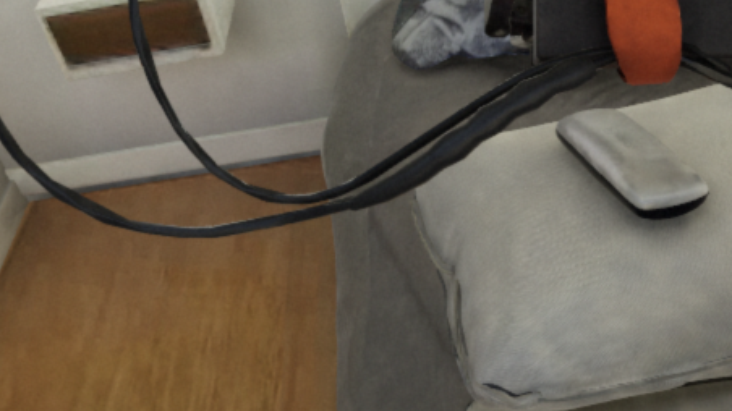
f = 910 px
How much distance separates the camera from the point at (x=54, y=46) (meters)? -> Approx. 1.62 m.
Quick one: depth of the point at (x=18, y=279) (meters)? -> Approx. 2.05 m.
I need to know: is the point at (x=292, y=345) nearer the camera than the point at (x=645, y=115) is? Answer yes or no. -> No.
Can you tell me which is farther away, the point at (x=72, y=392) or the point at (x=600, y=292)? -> The point at (x=72, y=392).
